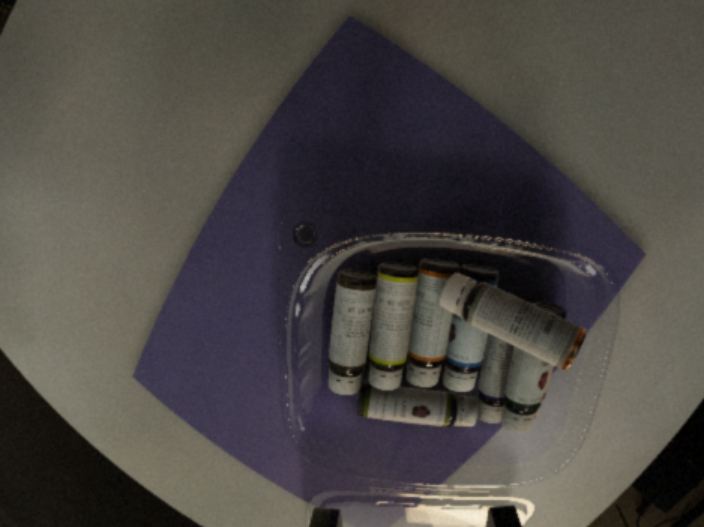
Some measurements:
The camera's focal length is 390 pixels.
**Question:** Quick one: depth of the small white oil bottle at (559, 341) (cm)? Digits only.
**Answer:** 17

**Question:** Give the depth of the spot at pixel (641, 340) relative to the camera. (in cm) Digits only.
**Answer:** 23

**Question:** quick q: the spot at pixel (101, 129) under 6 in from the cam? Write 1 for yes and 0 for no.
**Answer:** 0

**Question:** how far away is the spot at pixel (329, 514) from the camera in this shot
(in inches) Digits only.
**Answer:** 4

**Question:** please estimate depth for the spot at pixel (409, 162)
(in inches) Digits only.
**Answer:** 9

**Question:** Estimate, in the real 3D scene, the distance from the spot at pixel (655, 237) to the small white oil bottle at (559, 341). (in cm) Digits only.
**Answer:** 13

